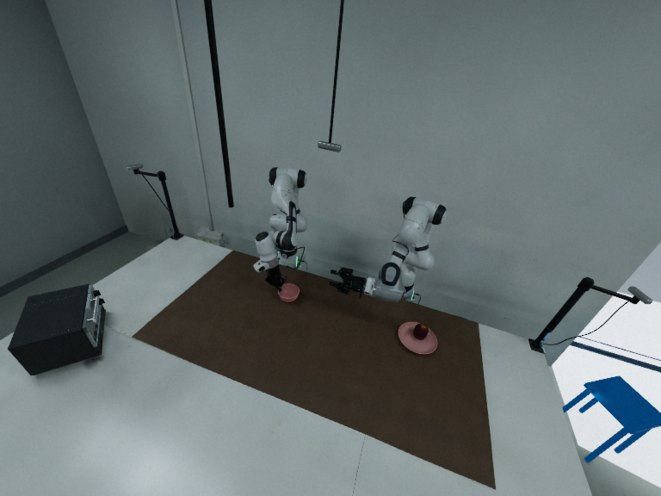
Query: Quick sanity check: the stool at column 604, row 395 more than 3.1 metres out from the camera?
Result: no
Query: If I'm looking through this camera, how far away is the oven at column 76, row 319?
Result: 1.16 metres.
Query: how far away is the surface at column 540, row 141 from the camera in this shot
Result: I'd say 1.58 metres.
